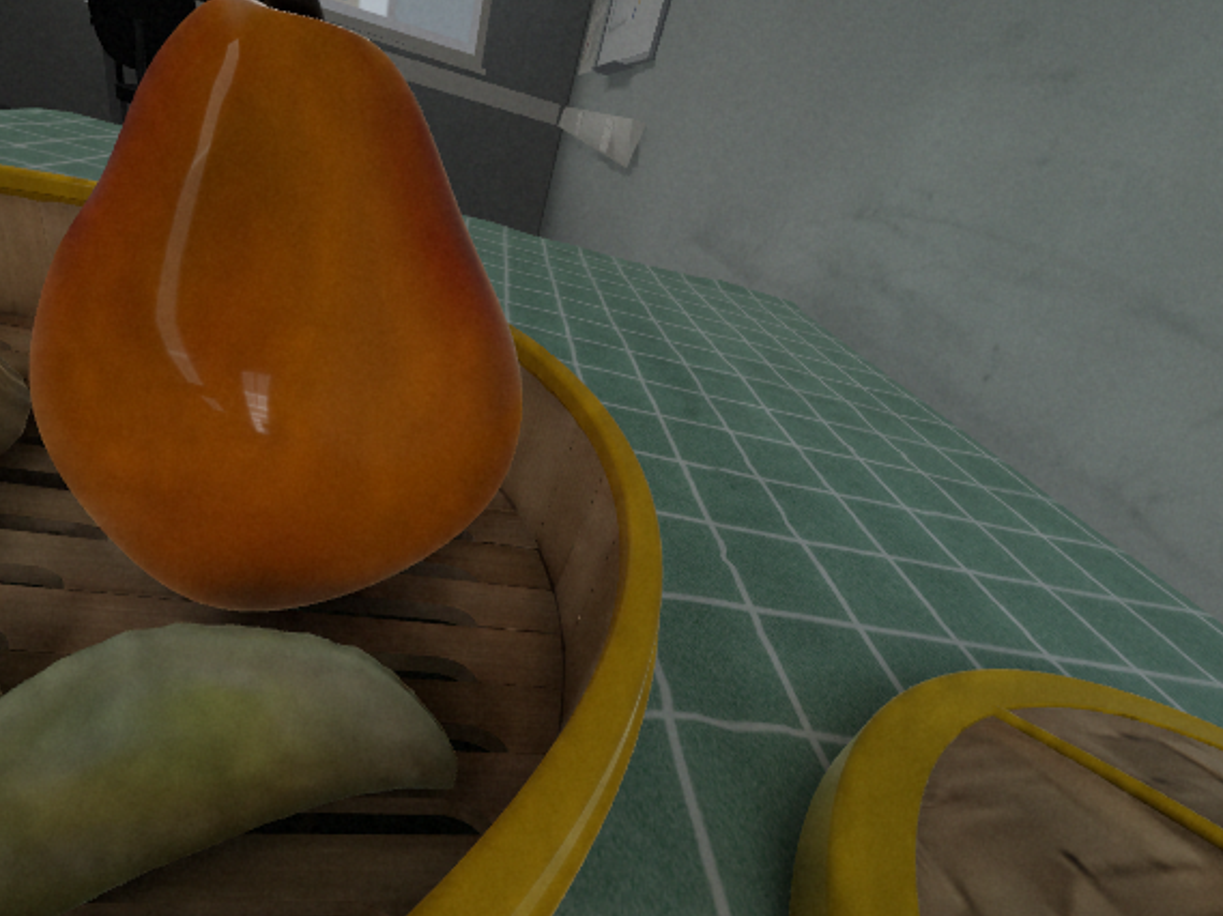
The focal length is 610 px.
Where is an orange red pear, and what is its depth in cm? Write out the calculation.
Location: (291, 390)
Edge pixels: (30, 358), (455, 200)
Apparent size = √((455 - 30)² + (358 - 200)²) = 453 px
Actual size ≈ 6.3 cm
Depth = focal length · actual size / apparent size = 610 · 6.3 / 453 = 8.5 cm
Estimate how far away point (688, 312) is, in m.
0.52
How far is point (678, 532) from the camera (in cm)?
22.2
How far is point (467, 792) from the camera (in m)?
0.09
